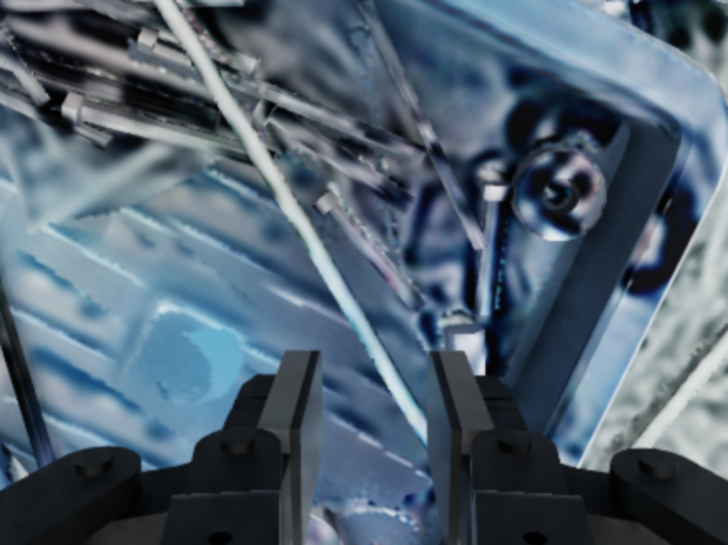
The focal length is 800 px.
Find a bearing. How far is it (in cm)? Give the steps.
Pixel: (526, 190)
Opposite edges: (513, 194), (606, 194)
Apparent span = 606 - 513 = 93 px
Real span: about 2.5 cm
Depth = focal length * real span / apparent span = 800 * 2.5 / 93 = 21.5 cm
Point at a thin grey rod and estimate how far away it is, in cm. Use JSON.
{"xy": [374, 132], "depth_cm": 21.5}
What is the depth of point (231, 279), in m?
0.229
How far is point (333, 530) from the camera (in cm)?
23.4
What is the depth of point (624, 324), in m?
0.199
